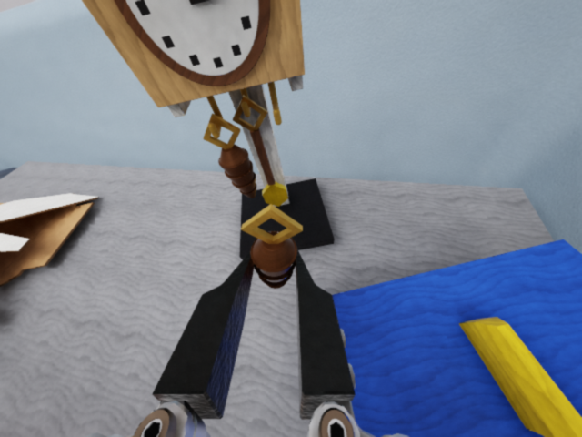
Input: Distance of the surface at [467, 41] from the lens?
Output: 20.0 centimetres.
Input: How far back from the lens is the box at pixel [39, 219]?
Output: 30.9 centimetres.
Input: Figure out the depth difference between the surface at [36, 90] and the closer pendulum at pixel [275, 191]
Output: 23.6 centimetres.
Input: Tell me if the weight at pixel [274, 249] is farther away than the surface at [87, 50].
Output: No.
